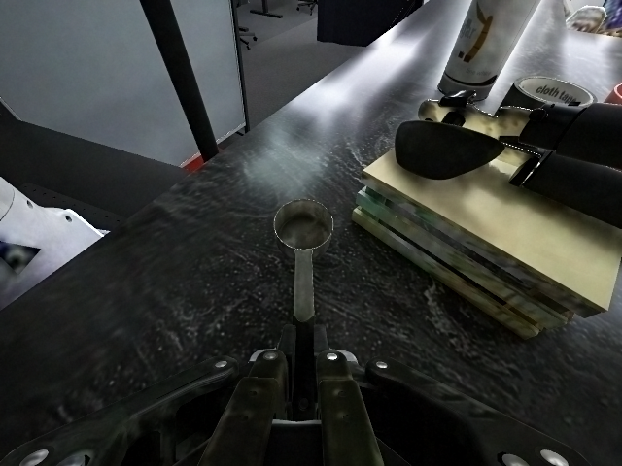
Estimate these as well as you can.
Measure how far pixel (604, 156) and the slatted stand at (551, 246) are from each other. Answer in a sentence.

The direct distance between pixel (604, 156) and the slatted stand at (551, 246) works out to 5.5 centimetres.

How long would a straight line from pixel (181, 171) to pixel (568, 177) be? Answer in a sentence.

The actual distance between pixel (181, 171) and pixel (568, 177) is close to 58.2 centimetres.

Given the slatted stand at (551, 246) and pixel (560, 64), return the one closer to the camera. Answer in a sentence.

When the slatted stand at (551, 246) and pixel (560, 64) are compared by distance to the camera, the closer is the slatted stand at (551, 246).

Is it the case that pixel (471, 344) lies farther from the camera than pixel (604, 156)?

yes

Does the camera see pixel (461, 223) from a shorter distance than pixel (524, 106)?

yes

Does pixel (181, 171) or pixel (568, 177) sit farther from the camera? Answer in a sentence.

From the camera's viewpoint, the farther of pixel (181, 171) and pixel (568, 177) is pixel (181, 171).

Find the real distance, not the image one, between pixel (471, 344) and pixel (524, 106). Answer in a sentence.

distance from pixel (471, 344) to pixel (524, 106) is roughly 30.1 centimetres

